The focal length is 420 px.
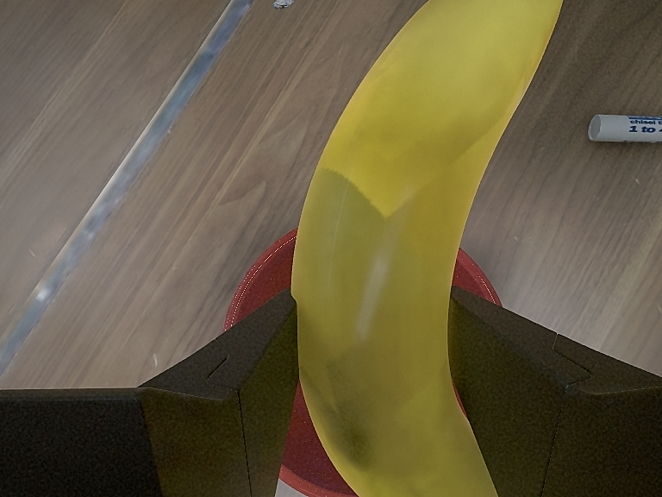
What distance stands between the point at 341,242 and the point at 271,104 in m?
0.28

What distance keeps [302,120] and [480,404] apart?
0.28m

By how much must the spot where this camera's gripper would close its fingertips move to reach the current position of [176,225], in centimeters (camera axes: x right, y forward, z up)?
(-12.6, 21.1, 3.3)

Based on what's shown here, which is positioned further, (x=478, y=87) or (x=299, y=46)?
(x=299, y=46)

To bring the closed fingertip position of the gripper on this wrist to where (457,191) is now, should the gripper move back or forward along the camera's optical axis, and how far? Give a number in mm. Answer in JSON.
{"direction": "back", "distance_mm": 23}

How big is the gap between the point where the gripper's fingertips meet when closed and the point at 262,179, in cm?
23.0

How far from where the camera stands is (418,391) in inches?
3.35

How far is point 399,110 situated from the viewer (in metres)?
0.09

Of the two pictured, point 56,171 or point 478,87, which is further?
point 56,171

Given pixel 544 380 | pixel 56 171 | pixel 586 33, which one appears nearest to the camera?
pixel 544 380

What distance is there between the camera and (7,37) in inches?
14.64

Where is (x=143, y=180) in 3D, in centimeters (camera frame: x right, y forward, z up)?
(-14.8, 33.2, 5.3)

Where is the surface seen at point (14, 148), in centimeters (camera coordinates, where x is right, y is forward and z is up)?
(-26.2, 34.9, 8.2)

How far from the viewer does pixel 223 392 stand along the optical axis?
0.187ft

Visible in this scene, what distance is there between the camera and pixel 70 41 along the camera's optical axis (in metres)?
0.36

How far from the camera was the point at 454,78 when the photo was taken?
0.09 metres

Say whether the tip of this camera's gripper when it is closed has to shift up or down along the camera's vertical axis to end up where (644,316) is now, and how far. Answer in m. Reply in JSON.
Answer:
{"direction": "down", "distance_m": 0.029}

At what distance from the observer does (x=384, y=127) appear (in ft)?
0.29

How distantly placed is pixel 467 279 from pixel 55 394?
0.23 meters

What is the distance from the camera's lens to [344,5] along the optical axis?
1.132ft

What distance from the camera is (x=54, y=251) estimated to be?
0.33 m

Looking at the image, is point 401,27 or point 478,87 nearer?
point 478,87

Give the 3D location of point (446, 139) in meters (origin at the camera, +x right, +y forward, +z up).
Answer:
(0.024, 0.087, 0.022)

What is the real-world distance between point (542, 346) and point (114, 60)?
40.0 centimetres

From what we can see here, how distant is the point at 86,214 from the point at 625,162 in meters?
0.40

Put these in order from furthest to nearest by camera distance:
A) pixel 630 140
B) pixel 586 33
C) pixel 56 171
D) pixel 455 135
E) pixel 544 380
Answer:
pixel 56 171
pixel 586 33
pixel 630 140
pixel 455 135
pixel 544 380

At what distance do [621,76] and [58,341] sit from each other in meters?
0.46
